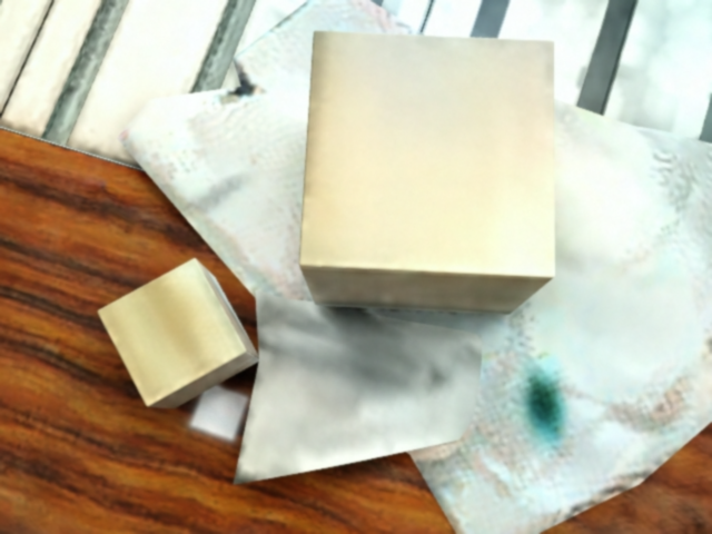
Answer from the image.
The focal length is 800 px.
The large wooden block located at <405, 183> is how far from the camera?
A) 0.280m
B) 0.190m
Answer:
B
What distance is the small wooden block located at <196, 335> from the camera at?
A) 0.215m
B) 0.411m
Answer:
A
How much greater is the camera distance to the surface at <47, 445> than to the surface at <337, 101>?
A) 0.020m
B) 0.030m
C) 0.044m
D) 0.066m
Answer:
C
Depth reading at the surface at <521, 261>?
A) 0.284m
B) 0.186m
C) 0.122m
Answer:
B
